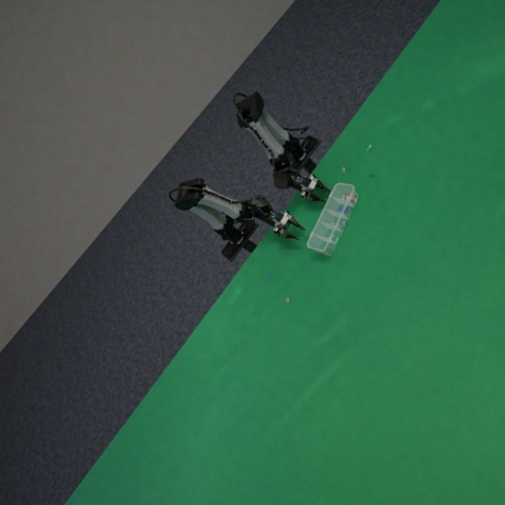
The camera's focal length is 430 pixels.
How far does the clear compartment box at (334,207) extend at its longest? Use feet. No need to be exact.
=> 1 foot.
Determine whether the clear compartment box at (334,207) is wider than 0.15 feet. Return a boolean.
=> True
